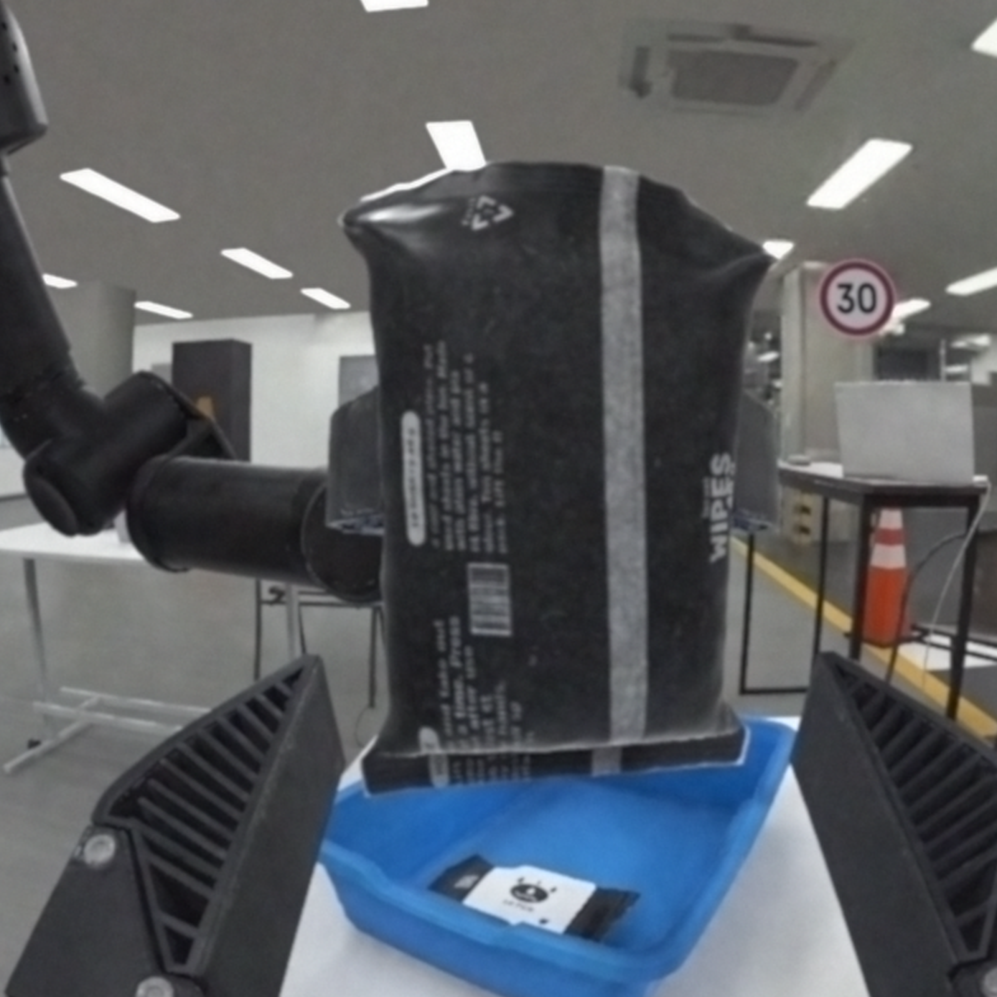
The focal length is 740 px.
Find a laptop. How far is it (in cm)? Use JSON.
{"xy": [875, 447], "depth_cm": 171.3}
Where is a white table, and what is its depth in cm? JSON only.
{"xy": [107, 551], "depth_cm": 171.2}
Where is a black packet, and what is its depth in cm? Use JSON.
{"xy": [607, 386], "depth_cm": 12.4}
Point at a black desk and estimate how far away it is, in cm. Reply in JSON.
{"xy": [869, 498], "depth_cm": 161.4}
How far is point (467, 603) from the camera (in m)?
0.126
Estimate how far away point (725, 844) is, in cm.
38.4
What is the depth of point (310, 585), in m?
0.413
